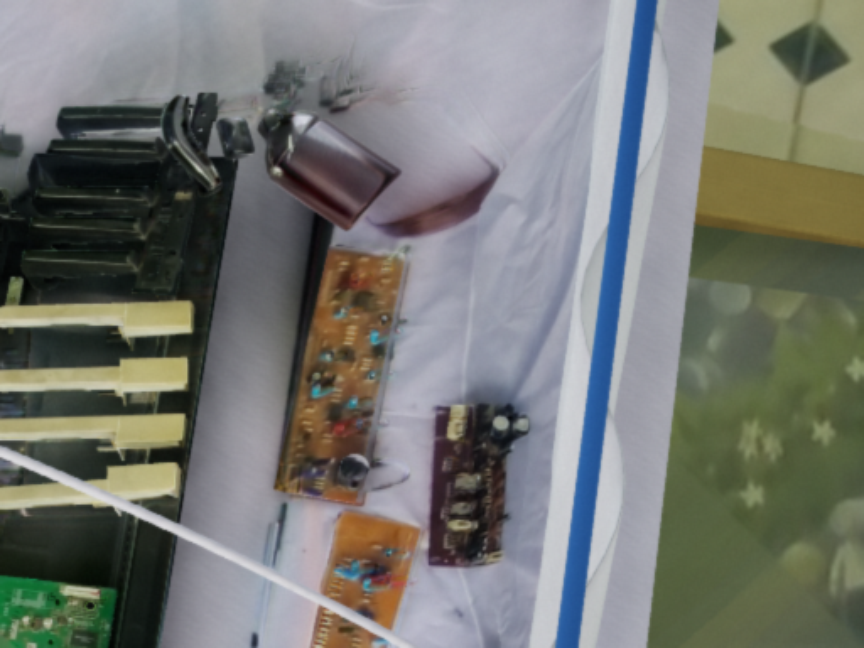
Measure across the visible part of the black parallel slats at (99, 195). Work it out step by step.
True size ≈ 12.1 cm
Edge pixels: (35, 192), (195, 201)
Apparent size = √((195 − 35)² + (201 − 192)²) = 160 px
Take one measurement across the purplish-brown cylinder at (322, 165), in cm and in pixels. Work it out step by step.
True size ≈ 10.5 cm
Edge pixels: (259, 123), (377, 203)
Apparent size = √((377 − 259)² + (203 − 123)²) = 143 px
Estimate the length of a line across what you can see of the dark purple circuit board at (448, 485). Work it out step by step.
True size ≈ 3.1 cm
Edge pixels: (432, 484), (475, 487)
Apparent size = √((475 − 432)² + (487 − 484)²) = 43 px
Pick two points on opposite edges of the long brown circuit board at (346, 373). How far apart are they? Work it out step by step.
True size ≈ 5.7 cm
Edge pixels: (302, 364), (379, 381)
Apparent size = √((379 − 302)² + (381 − 364)²) = 79 px
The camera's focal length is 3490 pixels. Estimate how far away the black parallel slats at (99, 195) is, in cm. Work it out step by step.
Distance = focal length × true size / apparent size = 3490 × 12.1 / 160 = 263.9 cm
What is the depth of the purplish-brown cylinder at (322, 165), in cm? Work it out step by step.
Distance = focal length × true size / apparent size = 3490 × 10.5 / 143 = 256.3 cm
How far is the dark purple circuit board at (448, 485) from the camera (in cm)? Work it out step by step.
Distance = focal length × true size / apparent size = 3490 × 3.1 / 43 = 251.6 cm
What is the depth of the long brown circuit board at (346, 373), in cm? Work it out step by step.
Distance = focal length × true size / apparent size = 3490 × 5.7 / 79 = 251.8 cm
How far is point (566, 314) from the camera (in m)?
2.476
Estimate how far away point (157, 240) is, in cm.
249.3
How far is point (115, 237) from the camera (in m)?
2.504
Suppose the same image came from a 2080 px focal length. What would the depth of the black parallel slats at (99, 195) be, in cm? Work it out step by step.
Distance = focal length × true size / apparent size = 2080 × 12.1 / 160 = 157.3 cm
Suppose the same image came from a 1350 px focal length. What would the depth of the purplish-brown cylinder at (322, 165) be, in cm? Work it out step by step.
Distance = focal length × true size / apparent size = 1350 × 10.5 / 143 = 99.1 cm
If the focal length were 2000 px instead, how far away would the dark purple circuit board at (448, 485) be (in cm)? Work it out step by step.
Distance = focal length × true size / apparent size = 2000 × 3.1 / 43 = 144.2 cm
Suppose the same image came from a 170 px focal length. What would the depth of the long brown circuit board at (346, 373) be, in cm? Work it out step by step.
Distance = focal length × true size / apparent size = 170 × 5.7 / 79 = 12.3 cm
